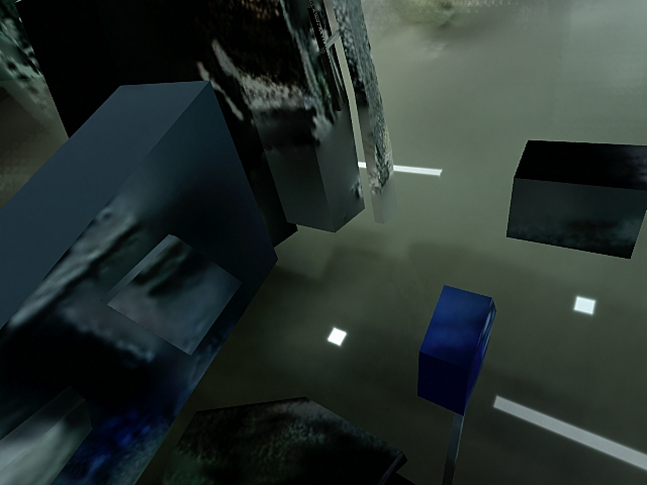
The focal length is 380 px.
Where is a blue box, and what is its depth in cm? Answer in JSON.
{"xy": [459, 361], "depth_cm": 44.5}
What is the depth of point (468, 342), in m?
0.45
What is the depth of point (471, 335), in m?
0.45
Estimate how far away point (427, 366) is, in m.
0.47
